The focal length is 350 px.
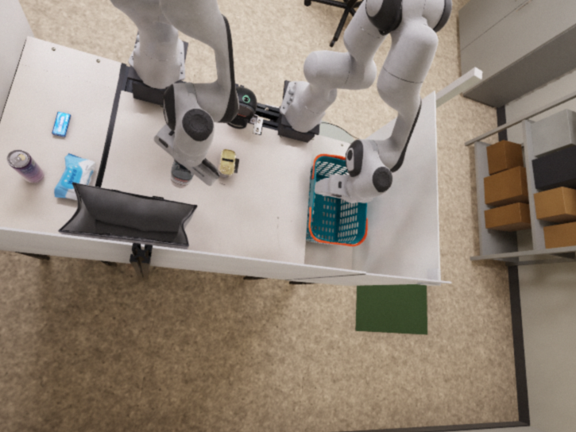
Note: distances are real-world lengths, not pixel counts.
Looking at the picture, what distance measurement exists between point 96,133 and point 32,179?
0.826 ft

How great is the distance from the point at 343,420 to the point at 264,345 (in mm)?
696

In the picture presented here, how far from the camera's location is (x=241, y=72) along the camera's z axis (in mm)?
2388

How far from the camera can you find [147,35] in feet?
3.249

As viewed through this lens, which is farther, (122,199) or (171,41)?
(171,41)

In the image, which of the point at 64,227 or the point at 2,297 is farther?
the point at 2,297

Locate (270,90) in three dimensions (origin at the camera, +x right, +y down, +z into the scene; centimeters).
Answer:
(-12.0, -87.6, 244.6)

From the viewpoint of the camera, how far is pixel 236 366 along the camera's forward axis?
2014mm

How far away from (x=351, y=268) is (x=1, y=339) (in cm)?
166.4

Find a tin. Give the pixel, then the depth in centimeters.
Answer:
(226, 172), 132.2 centimeters

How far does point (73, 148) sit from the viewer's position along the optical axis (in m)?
1.194

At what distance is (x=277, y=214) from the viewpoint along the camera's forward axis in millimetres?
1418

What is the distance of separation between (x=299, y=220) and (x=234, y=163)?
0.351m

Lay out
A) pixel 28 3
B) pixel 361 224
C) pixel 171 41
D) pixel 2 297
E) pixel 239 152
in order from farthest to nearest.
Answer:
1. pixel 28 3
2. pixel 2 297
3. pixel 361 224
4. pixel 239 152
5. pixel 171 41

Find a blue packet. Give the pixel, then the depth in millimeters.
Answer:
(59, 121), 1178 millimeters

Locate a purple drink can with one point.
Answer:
(28,163)

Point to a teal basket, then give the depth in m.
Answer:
(334, 158), 1.514 m

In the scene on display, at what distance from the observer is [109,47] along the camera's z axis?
2099 millimetres

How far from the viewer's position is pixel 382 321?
7.910 ft

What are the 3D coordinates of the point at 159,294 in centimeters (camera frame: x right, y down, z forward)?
(-70.4, 42.8, 194.1)

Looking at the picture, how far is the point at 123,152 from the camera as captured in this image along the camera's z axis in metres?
1.250
